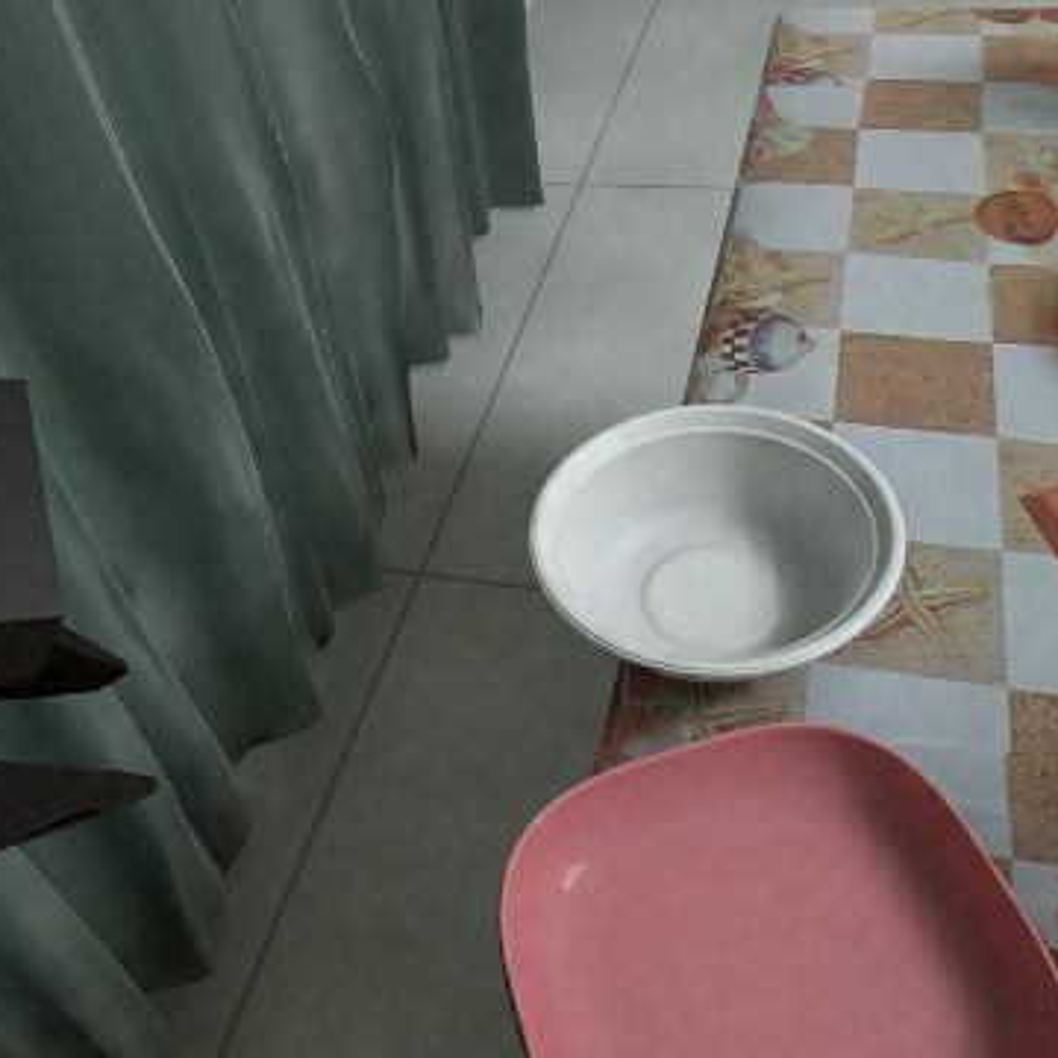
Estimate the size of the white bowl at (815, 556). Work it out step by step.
Actual span ~ 13.5 cm
Edges: (529, 543), (904, 543)
Span in the image = 904 - 529 = 375 px
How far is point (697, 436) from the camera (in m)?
0.462
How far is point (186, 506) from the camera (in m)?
0.835
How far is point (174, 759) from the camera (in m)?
0.862
